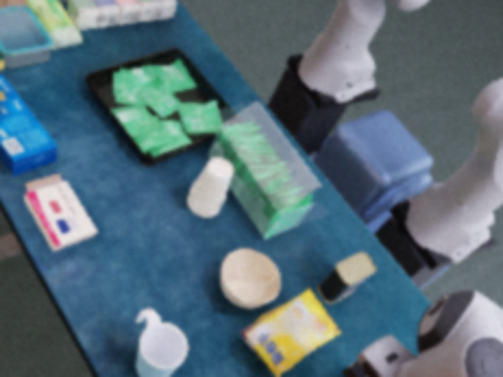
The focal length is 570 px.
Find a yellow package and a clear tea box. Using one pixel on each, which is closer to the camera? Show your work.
Yellow package: pixel (279, 330), depth ≈ 103.0 cm
Clear tea box: pixel (249, 134), depth ≈ 118.2 cm
Comparison: 103.0 < 118.2
Answer: yellow package
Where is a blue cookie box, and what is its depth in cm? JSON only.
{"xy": [9, 123], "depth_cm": 112.8}
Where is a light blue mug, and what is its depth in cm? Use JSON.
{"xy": [155, 356], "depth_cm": 100.2}
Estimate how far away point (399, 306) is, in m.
1.205
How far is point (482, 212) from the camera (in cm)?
117.5
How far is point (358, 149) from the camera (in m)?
1.397
